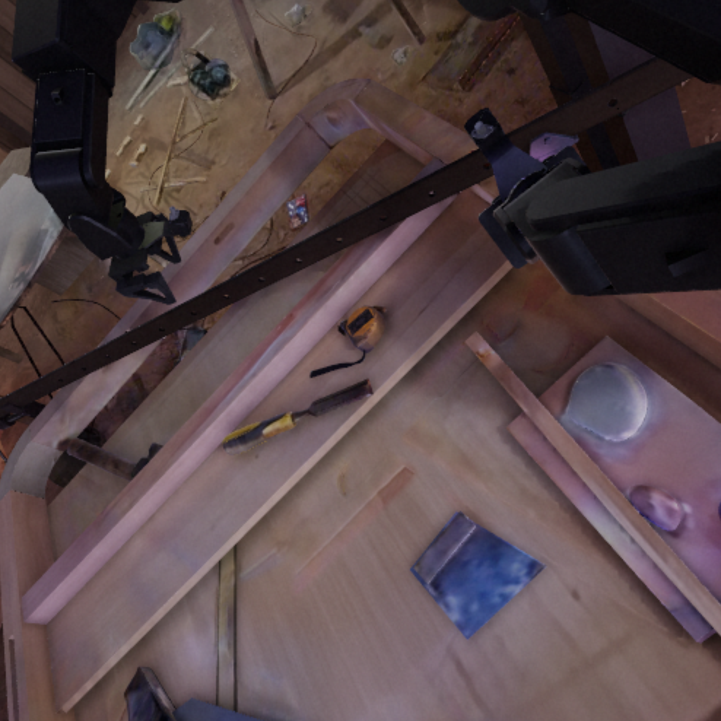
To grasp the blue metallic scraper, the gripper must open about 10.4 cm.
